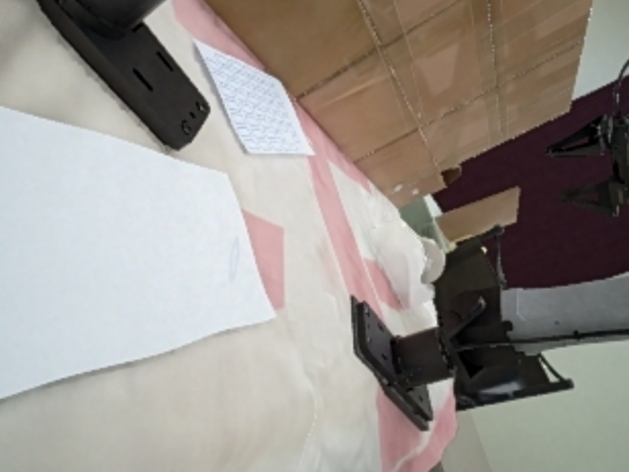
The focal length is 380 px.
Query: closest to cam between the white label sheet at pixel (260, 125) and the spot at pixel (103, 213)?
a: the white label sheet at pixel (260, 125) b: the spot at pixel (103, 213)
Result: b: the spot at pixel (103, 213)
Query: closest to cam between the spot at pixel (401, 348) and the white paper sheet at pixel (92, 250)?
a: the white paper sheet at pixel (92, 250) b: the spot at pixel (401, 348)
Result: a: the white paper sheet at pixel (92, 250)
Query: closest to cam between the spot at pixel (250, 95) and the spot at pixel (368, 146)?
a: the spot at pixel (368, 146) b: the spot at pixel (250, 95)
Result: b: the spot at pixel (250, 95)
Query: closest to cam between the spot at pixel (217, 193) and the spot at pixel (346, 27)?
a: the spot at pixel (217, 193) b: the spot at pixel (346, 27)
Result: a: the spot at pixel (217, 193)
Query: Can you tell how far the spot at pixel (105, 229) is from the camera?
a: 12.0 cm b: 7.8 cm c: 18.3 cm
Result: c: 18.3 cm
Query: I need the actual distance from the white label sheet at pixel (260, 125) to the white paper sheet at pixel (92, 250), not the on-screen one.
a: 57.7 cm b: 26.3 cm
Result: b: 26.3 cm
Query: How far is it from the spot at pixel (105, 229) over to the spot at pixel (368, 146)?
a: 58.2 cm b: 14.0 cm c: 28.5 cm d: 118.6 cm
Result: a: 58.2 cm
